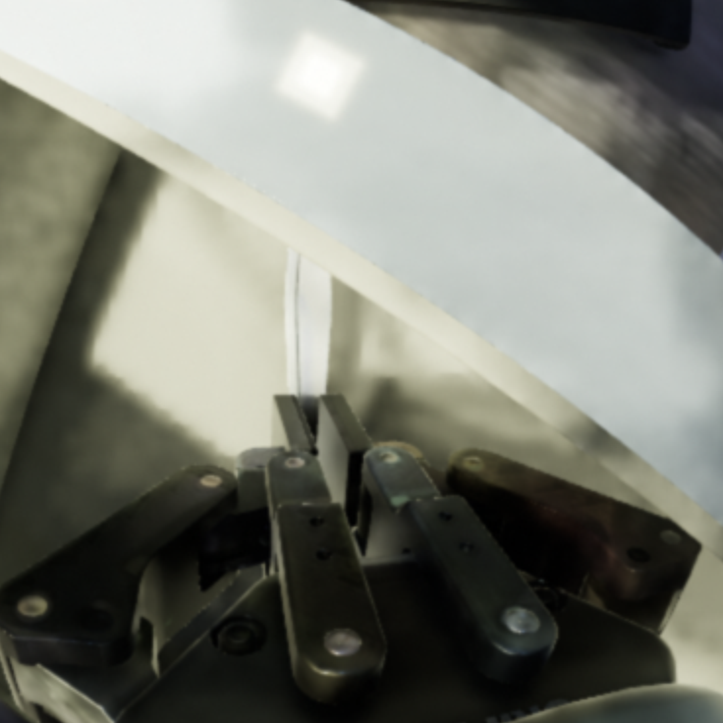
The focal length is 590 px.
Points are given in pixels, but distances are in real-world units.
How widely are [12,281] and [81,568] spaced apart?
11.6cm

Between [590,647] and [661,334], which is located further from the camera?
[590,647]

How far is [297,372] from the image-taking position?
161 mm

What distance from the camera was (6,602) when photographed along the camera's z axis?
0.071 m

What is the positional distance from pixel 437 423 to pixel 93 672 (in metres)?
0.140

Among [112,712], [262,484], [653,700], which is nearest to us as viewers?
[653,700]

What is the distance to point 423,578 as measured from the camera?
0.311 feet

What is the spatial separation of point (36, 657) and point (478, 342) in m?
0.077

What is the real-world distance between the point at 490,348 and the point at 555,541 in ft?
0.180

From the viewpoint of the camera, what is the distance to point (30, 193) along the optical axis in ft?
0.459

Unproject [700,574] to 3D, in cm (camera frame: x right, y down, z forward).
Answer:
(13.7, 8.1, 19.6)

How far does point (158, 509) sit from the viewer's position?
10.1cm

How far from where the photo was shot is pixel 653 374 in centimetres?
5.1

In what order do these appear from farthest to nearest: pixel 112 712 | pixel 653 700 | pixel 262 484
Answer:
1. pixel 262 484
2. pixel 112 712
3. pixel 653 700

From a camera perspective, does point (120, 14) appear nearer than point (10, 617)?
Yes

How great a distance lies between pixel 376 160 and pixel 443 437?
0.154 m

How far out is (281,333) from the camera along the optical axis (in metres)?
0.190

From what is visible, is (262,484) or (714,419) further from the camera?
(262,484)

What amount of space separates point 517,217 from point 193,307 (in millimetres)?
161

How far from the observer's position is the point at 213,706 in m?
0.065

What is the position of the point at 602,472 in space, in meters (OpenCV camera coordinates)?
(0.083, 0.037, 0.189)

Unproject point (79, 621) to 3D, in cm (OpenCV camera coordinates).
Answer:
(-3.8, 3.9, 7.2)

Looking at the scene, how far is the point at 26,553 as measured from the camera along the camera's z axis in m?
0.267
